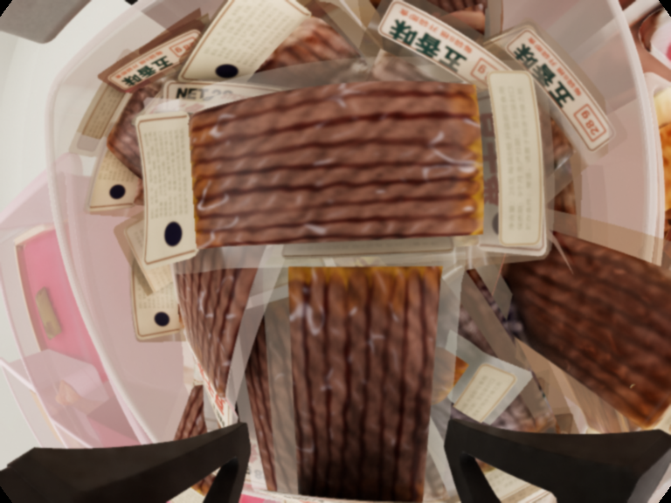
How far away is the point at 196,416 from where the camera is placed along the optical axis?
0.16m

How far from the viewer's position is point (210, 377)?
120 mm

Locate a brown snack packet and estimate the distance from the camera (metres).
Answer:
[347, 341], 0.093 metres

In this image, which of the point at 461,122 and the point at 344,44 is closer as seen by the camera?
the point at 461,122

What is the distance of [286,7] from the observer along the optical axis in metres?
0.08

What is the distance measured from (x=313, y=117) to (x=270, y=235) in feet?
0.14

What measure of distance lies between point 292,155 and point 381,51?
0.213 feet

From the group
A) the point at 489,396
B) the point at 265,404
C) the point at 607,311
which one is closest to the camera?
the point at 607,311

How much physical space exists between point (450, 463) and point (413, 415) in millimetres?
25

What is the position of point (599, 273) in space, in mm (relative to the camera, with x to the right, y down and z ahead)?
(98, 8, 72)

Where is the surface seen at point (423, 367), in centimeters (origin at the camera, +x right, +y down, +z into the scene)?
(3.2, 4.2, 9.3)

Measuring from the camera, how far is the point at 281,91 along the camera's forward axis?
0.08 meters

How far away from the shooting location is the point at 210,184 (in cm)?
9.3

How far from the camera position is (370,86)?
7.7 cm

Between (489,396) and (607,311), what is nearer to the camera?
(607,311)

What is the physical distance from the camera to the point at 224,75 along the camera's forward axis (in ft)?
0.36

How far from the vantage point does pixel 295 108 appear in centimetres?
8.1

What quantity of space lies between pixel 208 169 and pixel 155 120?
3.9 centimetres
